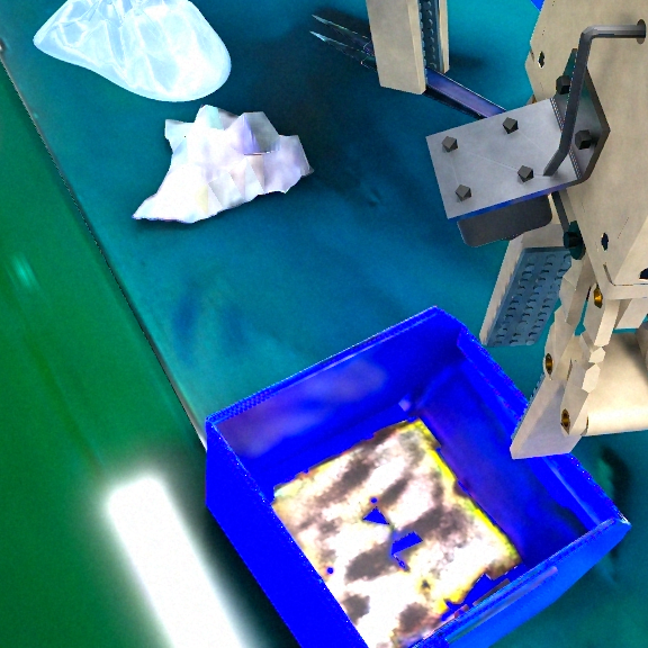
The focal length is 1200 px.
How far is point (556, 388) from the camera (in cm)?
35.2
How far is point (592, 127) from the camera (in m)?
0.29
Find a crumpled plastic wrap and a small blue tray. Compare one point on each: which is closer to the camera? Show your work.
Crumpled plastic wrap: pixel (107, 38), depth: about 57.7 cm
Small blue tray: pixel (277, 425), depth: about 45.2 cm
Compare the depths: 45.2 < 57.7
Closer: small blue tray
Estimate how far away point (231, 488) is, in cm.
43.0
